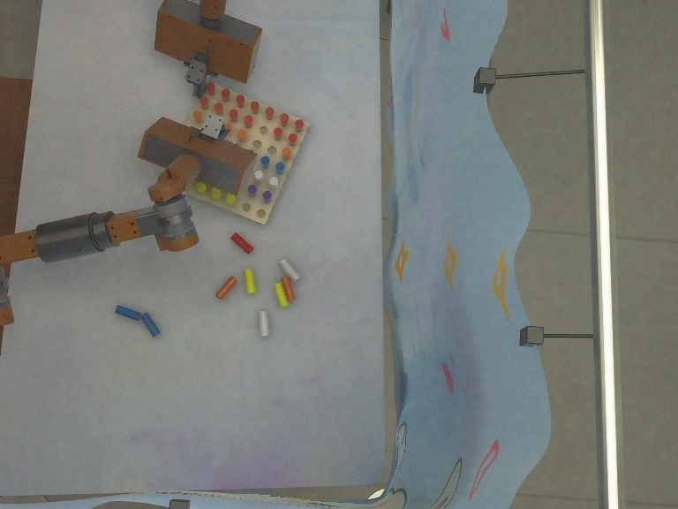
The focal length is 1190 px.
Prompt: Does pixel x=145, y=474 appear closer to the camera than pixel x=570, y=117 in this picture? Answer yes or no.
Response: yes

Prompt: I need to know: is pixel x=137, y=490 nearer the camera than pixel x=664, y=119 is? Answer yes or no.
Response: yes

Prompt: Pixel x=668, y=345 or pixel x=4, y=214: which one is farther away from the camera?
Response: pixel x=668, y=345

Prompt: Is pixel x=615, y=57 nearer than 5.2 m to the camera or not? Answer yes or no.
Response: yes

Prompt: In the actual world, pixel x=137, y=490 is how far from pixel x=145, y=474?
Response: 0.03 m

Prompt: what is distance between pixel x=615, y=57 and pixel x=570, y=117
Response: 0.19 m

